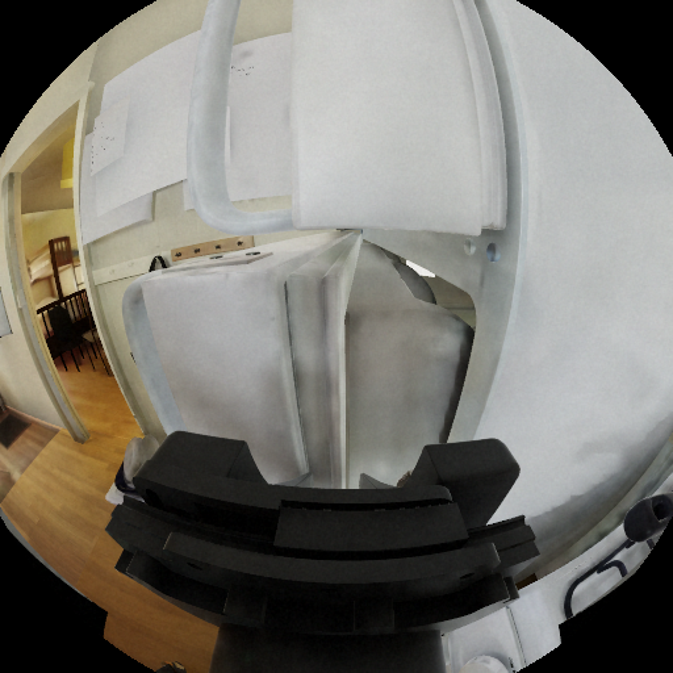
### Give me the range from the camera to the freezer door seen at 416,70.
Approximately 5.6 centimeters.

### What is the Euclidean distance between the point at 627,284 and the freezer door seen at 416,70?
Around 16.0 centimeters, point to point.

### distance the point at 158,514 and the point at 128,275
They're about 113.7 centimeters apart.

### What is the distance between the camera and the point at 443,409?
Somewhere near 17.2 centimeters.

